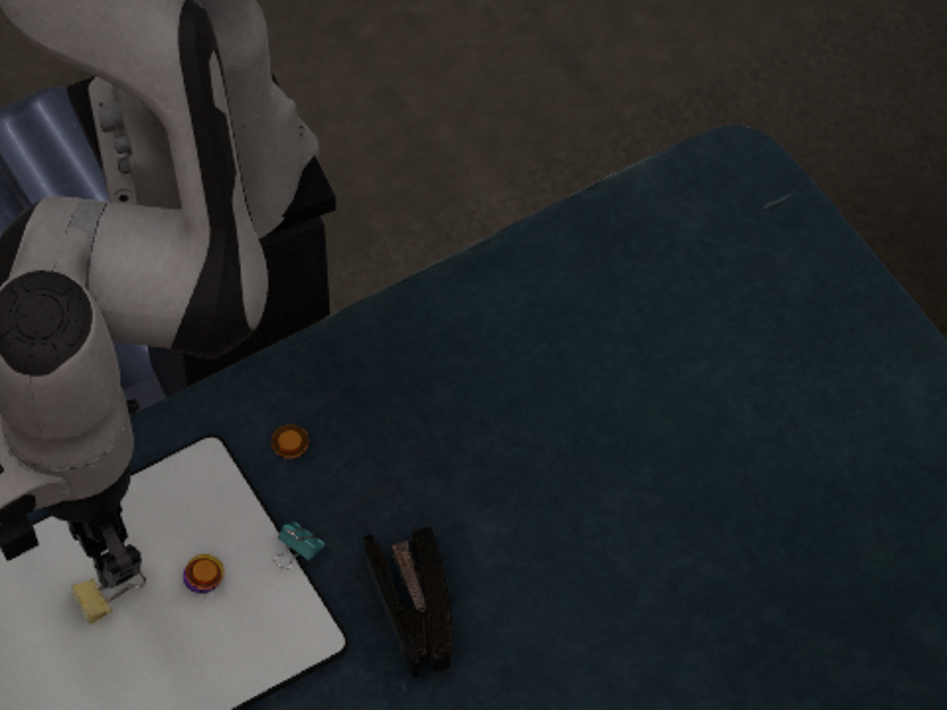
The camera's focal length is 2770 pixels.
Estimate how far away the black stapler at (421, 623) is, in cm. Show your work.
Actual size ≈ 10.9 cm
Endpoints: (398, 542), (435, 672)
Apparent size = √((435 − 398)² + (672 − 542)²) = 135 px
Distance = focal length × actual size ÷ apparent size = 2770 × 10.9 ÷ 135 = 223.7 cm
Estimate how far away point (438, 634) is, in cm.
212.3
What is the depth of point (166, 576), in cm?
218.1
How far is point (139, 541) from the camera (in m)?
2.198
